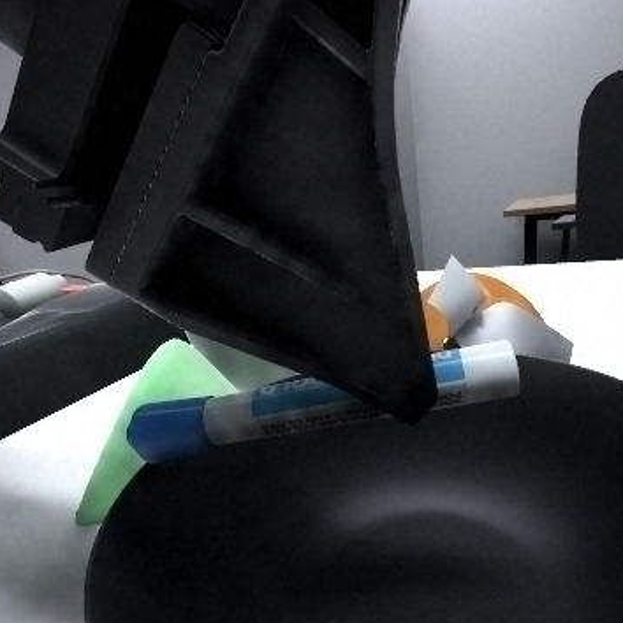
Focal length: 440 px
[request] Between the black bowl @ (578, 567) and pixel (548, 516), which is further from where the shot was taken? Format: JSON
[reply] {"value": "pixel (548, 516)"}
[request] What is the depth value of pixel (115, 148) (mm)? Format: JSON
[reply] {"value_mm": 115}
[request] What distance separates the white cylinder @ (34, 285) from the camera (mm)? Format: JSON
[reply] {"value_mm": 605}
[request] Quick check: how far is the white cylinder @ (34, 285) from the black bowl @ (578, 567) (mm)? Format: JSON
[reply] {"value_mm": 645}
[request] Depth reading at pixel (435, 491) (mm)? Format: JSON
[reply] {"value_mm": 186}
